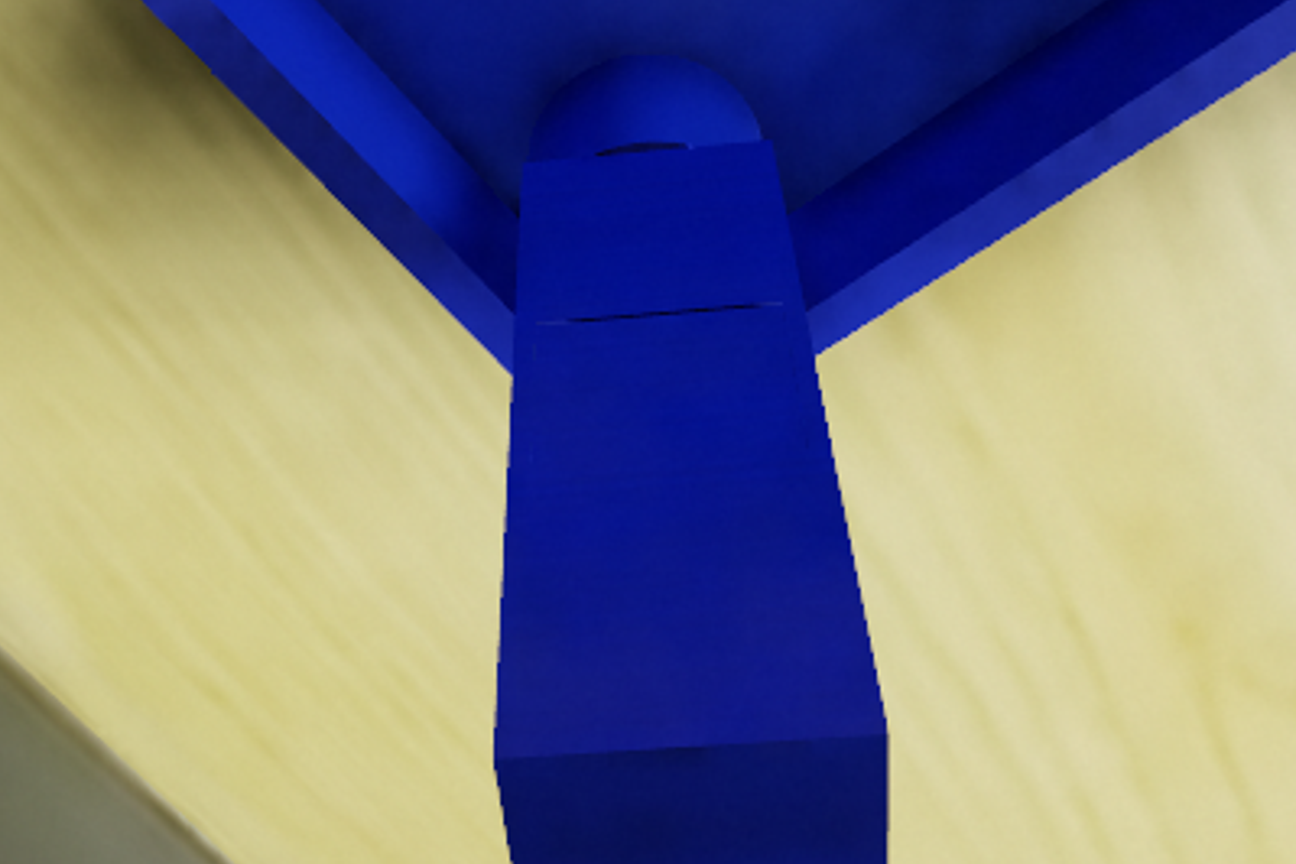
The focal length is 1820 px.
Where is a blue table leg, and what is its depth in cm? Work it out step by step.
Pixel: (712, 670)
Edges: (500, 581), (853, 563)
Apparent size = √((853 − 500)² + (581 − 563)²) = 353 px
Physical size ≈ 2.9 cm
Distance = focal length × physical size / apparent size = 1820 × 2.9 / 353 = 15.0 cm
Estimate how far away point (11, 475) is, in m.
0.28
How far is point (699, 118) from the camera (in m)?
0.22
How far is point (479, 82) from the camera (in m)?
0.24
